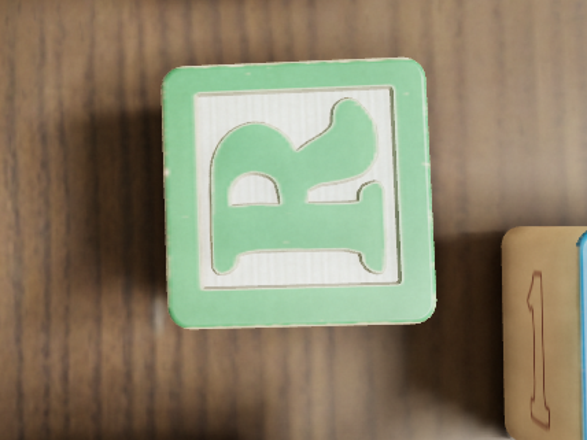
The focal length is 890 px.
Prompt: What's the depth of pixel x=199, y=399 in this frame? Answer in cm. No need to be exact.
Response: It's roughly 13cm from the lens.

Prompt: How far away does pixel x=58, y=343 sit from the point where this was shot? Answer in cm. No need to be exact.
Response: Close to 13cm.

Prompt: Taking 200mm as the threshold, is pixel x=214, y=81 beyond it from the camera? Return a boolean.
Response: false

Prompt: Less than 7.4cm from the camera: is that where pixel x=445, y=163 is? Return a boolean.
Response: false

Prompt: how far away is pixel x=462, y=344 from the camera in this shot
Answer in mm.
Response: Maybe 133mm.

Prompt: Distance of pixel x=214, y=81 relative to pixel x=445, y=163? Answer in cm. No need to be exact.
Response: My estimate is 5cm.

